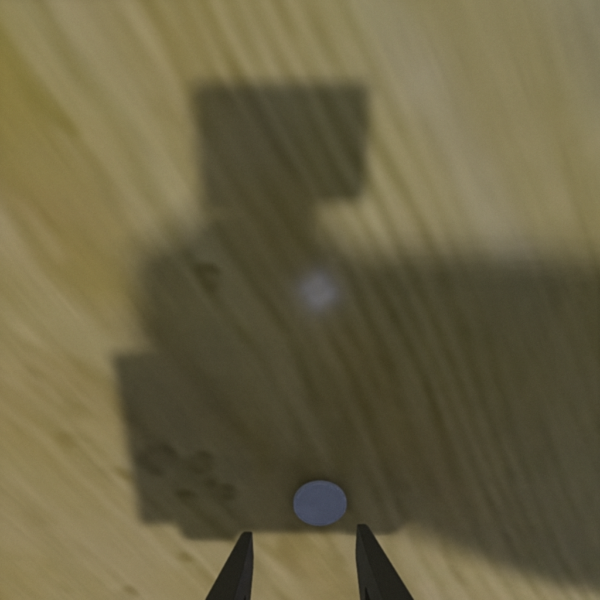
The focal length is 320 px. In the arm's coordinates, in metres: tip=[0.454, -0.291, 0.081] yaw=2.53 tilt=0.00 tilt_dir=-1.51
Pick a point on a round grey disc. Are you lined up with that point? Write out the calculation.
Round grey disc: pixel (320, 504)
Where the gripper would land: (304, 504)
Error right in the picture ≈ 0.006 m
Error up in the picture ≈ 0.000 m
Picture right, in the arm's axes = (cos(yaw), sin(yaw)) = (cos(2.53), sin(2.53)) = (-0.819, 0.574)
Picture up, in the arm's axes = (-sin(yaw), cos(yaw)) = (-0.574, -0.819)
Move = error right × picture right + error up × picture up = 0.006 × (-0.819, 0.574) + 0.000 × (-0.574, -0.819) = (-0.005, 0.003) m
Target = tip + move = (0.454, -0.291) + (-0.005, 0.003) = (0.449, -0.288) m
Length of the move = √((-0.005)² + 0.003²) = 0.006 m
Lined up (within 0.02 m)? 0.006 < 0.02, so yes
